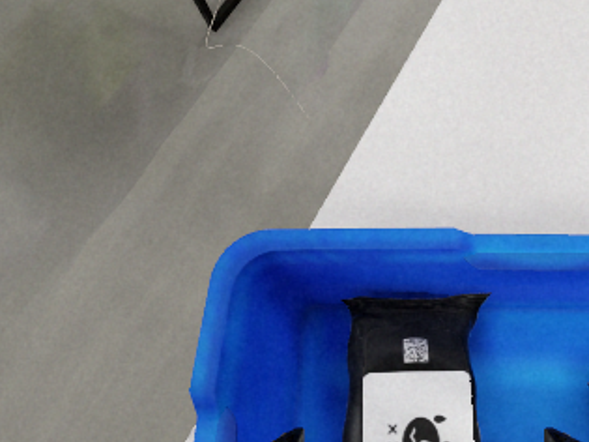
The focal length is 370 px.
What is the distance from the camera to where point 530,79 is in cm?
26.1

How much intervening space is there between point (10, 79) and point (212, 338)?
5.411ft

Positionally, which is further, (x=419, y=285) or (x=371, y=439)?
(x=419, y=285)

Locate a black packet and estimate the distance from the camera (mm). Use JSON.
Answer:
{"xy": [393, 354], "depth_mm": 185}

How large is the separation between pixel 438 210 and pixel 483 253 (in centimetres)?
8.7

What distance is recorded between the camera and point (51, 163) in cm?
136.6

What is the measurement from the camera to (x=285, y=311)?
226mm

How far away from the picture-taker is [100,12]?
5.088ft

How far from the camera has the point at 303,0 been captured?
4.491 feet

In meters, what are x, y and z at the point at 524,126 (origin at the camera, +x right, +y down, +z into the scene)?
(0.179, -0.073, 0.250)

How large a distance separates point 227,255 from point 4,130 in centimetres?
152.0

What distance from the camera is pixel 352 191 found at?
0.270 meters

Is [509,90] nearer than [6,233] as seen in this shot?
Yes

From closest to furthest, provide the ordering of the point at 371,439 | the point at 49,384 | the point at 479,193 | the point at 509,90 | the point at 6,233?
the point at 371,439 < the point at 479,193 < the point at 509,90 < the point at 49,384 < the point at 6,233

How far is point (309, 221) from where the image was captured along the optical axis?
108.6 centimetres

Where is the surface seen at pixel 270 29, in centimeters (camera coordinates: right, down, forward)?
(-3.9, -64.9, 135.9)

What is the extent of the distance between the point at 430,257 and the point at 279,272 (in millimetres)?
79

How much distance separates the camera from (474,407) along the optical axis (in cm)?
16.7
